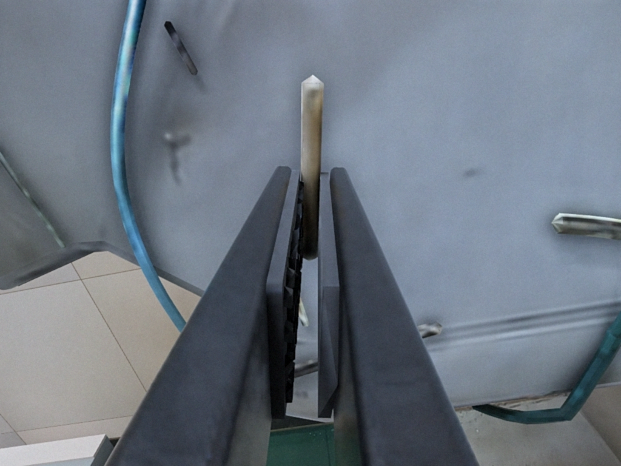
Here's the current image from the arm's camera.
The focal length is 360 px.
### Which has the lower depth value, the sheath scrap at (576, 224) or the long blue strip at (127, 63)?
the long blue strip

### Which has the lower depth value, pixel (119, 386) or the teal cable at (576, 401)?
the teal cable at (576, 401)

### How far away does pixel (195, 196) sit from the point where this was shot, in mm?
127 mm

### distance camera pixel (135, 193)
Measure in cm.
12.7 cm

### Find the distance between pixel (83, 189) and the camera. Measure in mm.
127 mm

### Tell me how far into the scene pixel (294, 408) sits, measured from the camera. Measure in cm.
17.3 cm

